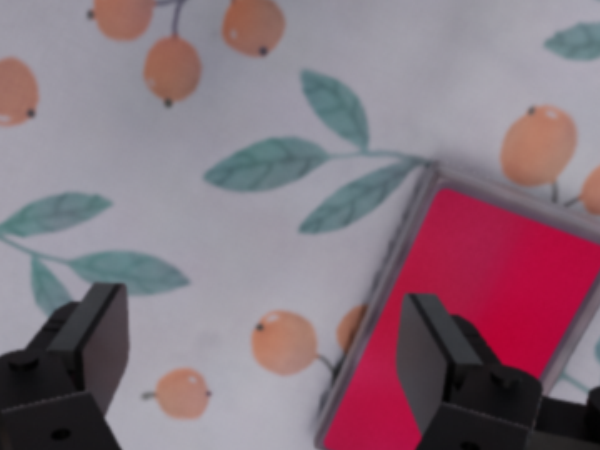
z offset point (539, 285) from point (107, 339)	11.0 cm.
viewer distance to point (442, 347)	12.2 cm.
depth excess of point (597, 250) over point (69, 335)	12.1 cm.
distant one of point (437, 197), point (30, 440)	Point (437, 197).
point (69, 335) to point (597, 250) dist	19.5 cm.
distance from point (442, 347) to point (107, 339)	6.8 cm.
